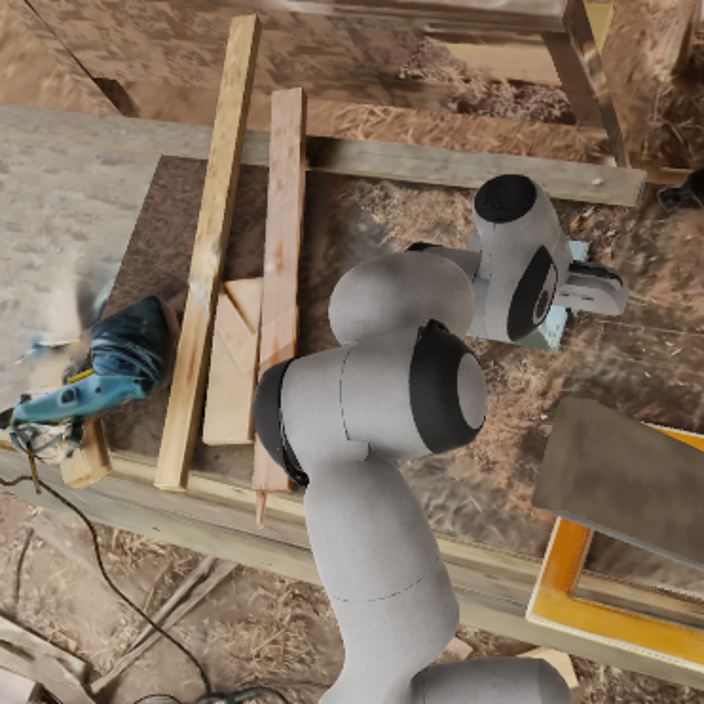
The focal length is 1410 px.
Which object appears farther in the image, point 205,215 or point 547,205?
point 205,215

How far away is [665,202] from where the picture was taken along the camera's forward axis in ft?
6.036

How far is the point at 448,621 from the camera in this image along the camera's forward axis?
127.2 cm

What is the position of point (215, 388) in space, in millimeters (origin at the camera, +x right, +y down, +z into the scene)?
(-189, 49, 1951)

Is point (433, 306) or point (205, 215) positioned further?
point (205, 215)

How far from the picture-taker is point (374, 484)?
1216mm

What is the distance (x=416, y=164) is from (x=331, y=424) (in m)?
0.813

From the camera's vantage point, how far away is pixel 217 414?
193.5cm

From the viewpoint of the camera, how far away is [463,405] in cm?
123.0

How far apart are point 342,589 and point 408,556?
0.218 feet

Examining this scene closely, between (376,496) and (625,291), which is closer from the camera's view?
(376,496)

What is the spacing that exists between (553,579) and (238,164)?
0.783 metres

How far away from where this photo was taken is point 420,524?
124.2 cm

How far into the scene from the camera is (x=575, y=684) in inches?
96.25

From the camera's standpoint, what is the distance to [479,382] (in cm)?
124.8

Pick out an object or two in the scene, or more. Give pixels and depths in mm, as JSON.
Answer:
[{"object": "reddish board", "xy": [287, 295], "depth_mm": 1961}]

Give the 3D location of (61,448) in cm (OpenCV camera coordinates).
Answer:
(-41.7, 13.7, 199.9)

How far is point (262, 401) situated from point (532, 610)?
56.2 centimetres
